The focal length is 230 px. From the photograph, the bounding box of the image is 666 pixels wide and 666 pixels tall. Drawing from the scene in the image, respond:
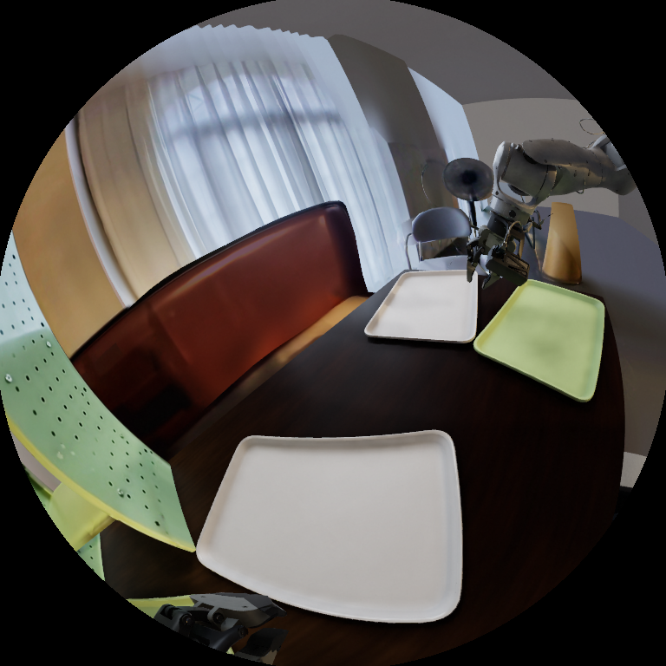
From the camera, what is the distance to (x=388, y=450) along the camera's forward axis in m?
0.251

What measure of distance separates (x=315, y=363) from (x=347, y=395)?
0.388 feet

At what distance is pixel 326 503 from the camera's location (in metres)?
0.216

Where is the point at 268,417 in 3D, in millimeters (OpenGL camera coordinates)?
(-109, -143, -366)

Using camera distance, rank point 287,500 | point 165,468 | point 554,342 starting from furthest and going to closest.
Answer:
point 165,468
point 554,342
point 287,500

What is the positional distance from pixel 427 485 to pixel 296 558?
164 millimetres

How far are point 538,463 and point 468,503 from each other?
0.307 ft

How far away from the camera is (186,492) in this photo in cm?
26.3

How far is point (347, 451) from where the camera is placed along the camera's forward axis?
26.9cm

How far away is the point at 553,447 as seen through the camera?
157 millimetres

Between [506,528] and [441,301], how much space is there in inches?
17.54

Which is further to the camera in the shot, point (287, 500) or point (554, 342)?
point (554, 342)

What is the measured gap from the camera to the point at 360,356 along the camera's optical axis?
423mm

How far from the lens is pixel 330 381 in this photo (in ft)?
1.295

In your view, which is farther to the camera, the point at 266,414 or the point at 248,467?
the point at 266,414

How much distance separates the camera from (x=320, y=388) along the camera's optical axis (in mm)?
387

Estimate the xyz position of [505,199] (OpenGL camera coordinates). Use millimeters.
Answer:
(273, 211, -255)
